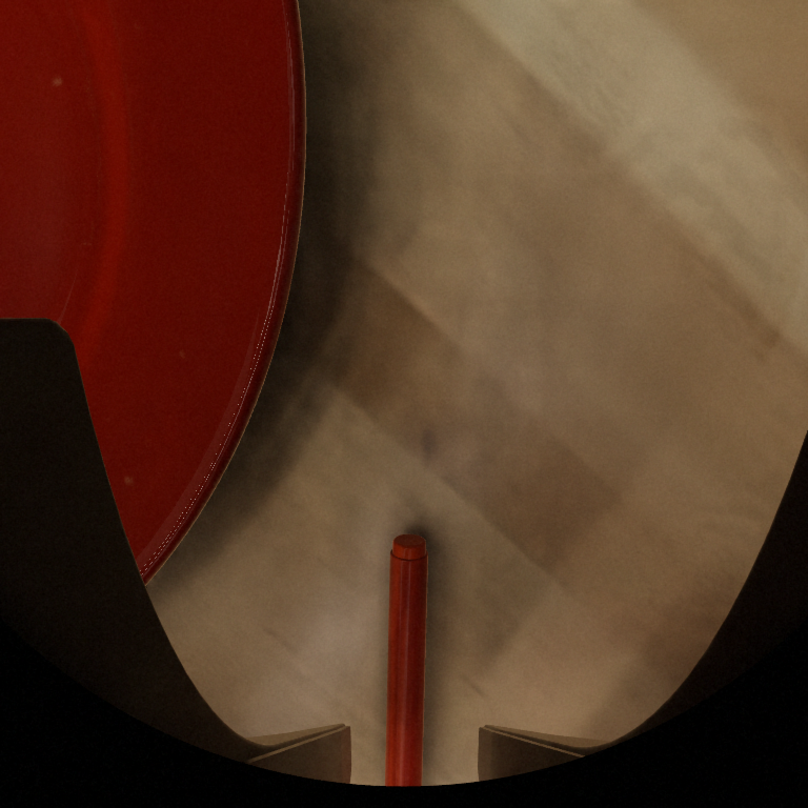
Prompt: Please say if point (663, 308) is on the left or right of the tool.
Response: Point (663, 308)? right.

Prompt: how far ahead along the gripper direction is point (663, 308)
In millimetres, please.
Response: Point (663, 308) is 22 millimetres ahead.

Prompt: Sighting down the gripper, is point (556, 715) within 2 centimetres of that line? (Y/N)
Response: N

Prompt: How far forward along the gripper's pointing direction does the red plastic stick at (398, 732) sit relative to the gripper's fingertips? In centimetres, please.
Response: I'd say 0.8 centimetres.

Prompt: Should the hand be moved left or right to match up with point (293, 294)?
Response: Going by the photo, left.

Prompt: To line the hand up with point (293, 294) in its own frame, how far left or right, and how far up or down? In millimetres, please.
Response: Move the gripper 27 millimetres to the left and 98 millimetres up.

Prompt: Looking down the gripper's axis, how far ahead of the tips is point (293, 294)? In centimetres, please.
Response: 2.2 centimetres or so.

